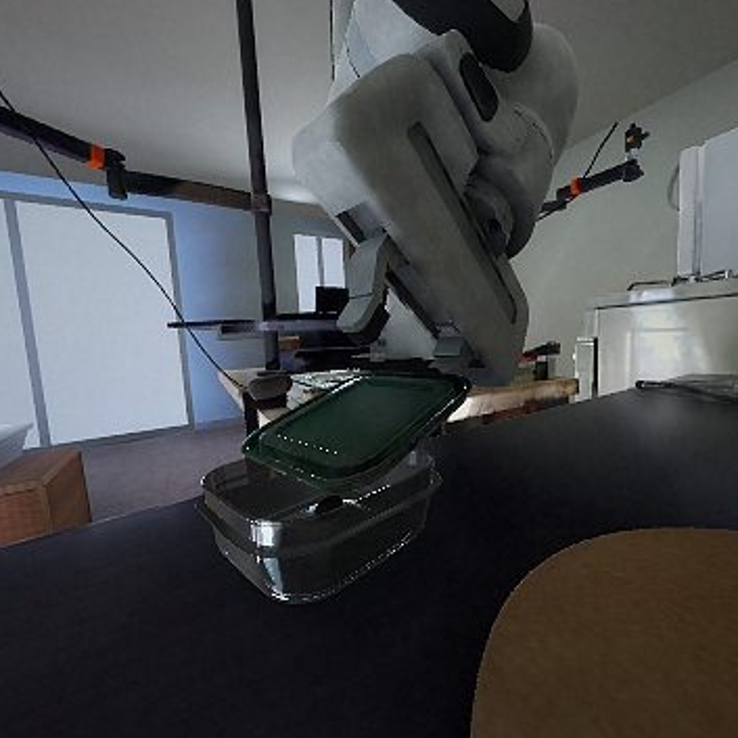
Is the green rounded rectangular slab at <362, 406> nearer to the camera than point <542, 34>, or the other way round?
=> The green rounded rectangular slab at <362, 406>
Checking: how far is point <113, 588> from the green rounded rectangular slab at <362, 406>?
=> About 11.9 cm
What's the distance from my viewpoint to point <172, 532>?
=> About 17.1 cm
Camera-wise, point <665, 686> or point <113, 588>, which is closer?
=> Point <665, 686>
